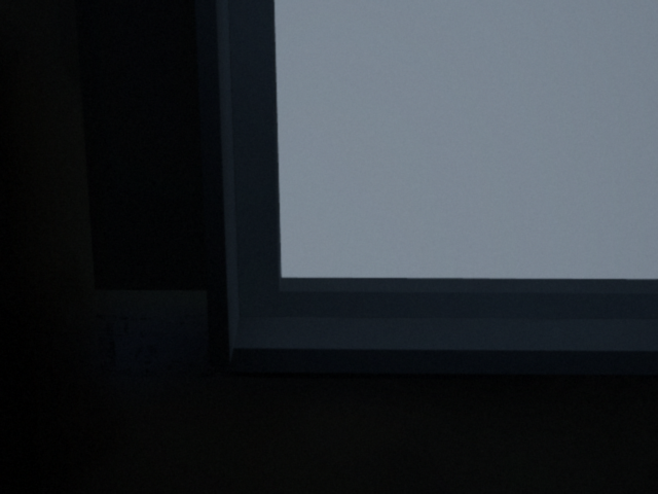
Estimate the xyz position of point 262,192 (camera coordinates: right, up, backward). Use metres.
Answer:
(-0.067, 0.054, -1.919)

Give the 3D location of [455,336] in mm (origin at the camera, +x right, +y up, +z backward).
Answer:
(128, -90, -1929)

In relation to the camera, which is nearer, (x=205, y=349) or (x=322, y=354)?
(x=322, y=354)

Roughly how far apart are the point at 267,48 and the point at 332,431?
1.523 feet

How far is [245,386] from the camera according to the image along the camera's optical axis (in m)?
2.076

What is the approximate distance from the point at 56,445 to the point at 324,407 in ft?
0.992

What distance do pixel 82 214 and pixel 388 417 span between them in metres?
0.399

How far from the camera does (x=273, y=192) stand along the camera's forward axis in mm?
1919

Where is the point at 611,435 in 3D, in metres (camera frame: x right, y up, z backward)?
(0.308, -0.206, -2.082)

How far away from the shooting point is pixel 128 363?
2.070m

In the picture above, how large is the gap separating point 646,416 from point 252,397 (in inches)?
16.84

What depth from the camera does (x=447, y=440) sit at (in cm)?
209.3

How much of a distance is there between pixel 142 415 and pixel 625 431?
528 mm

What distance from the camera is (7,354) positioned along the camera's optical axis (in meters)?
2.072

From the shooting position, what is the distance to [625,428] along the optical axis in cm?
207.8

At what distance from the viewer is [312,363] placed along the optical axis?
191.5 cm

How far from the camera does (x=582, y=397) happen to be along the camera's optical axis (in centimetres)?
206.5

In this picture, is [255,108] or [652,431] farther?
[652,431]

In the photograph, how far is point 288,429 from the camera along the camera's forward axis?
6.874 feet

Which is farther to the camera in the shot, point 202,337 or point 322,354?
point 202,337

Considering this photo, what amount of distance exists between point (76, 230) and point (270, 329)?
238 mm
